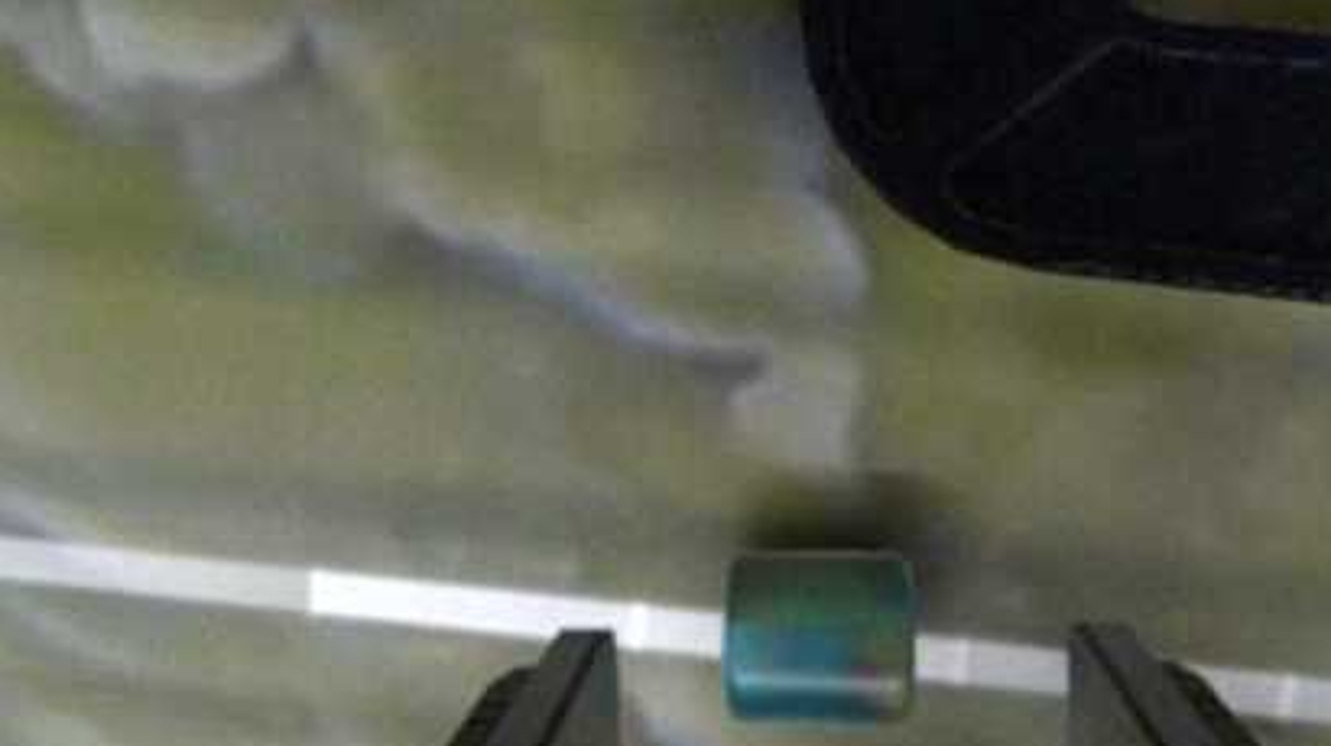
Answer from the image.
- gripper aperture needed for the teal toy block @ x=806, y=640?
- About 0.028 m, judging by the image.
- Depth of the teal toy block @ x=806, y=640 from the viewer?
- About 0.164 m from the camera.
